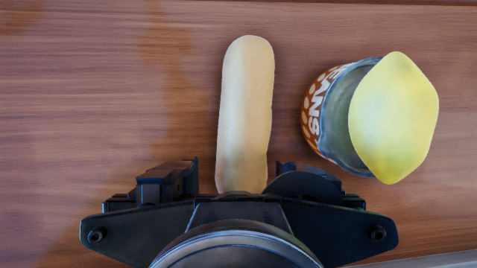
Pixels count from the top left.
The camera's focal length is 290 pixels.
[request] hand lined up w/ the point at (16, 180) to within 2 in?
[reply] no
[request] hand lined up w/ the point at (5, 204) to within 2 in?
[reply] no
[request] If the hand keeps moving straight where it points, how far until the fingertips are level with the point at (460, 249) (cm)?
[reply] I'd say 5.8 cm.
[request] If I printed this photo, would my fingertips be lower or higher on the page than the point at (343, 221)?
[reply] The fingertips are higher in the photo.
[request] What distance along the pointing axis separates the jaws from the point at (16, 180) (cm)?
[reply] 0.6 cm in the pointing direction.
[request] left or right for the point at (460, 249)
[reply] I'm going with right.
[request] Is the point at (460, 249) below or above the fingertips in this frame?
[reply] In the frame, the point at (460, 249) is below the fingertips.
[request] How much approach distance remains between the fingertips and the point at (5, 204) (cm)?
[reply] About 0.5 cm, forward only.
